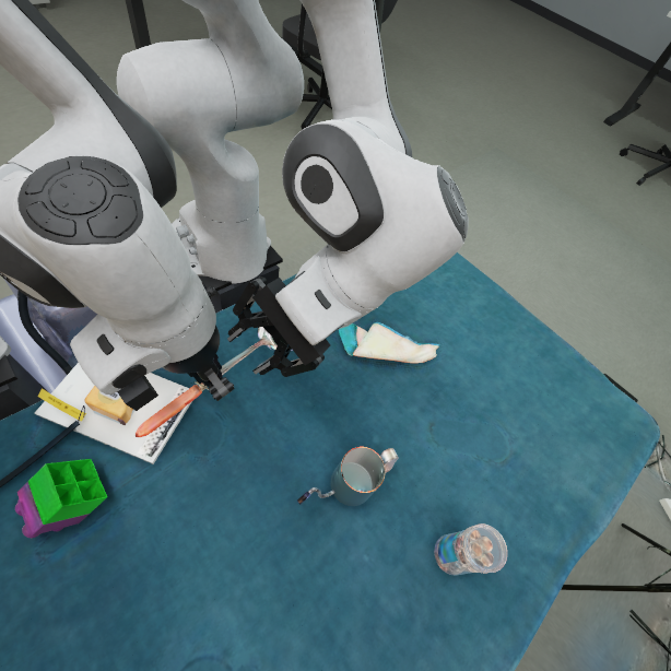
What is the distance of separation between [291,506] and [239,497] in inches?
3.01

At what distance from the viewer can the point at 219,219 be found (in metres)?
0.68

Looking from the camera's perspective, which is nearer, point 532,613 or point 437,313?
point 532,613

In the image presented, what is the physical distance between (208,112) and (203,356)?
32.8 centimetres

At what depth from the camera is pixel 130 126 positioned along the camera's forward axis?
334mm

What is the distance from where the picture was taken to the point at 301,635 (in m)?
0.50

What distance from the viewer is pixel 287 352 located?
53.0 cm

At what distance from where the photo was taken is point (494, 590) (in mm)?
564

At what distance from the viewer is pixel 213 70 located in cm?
50.2

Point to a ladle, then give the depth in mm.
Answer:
[165, 411], 528 mm

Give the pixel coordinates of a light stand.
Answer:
[669,588]

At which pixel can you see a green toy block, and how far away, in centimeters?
[56,492], 47.4 centimeters

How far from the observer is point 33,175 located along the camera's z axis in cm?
25.4

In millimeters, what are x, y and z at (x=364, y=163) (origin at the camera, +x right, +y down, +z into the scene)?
(25, -147, 339)

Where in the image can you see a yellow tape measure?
(72,410)

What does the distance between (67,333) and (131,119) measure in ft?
1.74

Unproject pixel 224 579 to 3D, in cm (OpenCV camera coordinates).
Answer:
(-14.7, 32.3, 52.2)

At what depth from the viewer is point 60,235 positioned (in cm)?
24.5

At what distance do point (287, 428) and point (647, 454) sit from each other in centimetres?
66.9

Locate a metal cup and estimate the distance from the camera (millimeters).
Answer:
(358, 483), 617 millimeters

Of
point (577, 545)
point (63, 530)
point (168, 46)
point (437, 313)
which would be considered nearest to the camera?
point (168, 46)

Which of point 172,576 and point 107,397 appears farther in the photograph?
point 107,397
